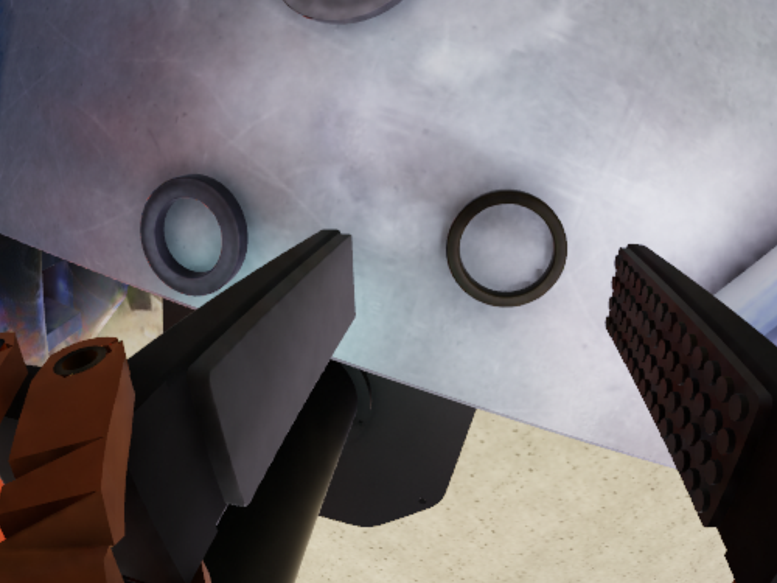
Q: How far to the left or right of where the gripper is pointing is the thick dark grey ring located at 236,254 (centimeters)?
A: 7.7 left
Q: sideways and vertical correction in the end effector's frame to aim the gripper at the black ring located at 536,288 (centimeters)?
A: 1.7 right, 1.4 down
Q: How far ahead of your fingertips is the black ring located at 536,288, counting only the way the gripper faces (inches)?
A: 1.2
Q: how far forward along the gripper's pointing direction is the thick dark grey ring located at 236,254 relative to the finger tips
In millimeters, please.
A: 27
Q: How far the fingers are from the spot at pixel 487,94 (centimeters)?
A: 5.5
